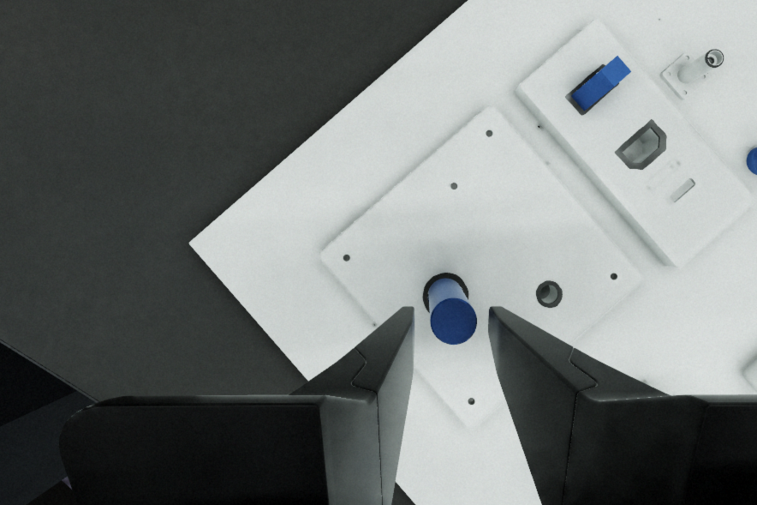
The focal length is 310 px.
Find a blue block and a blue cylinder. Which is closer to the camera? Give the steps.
Blue block: at (594, 86), depth: about 13.5 cm
Blue cylinder: at (450, 301), depth: about 10.5 cm
Comparison: 10.5 < 13.5
Closer: blue cylinder
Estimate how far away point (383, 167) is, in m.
0.155
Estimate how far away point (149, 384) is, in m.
0.161
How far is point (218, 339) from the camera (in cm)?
16.1
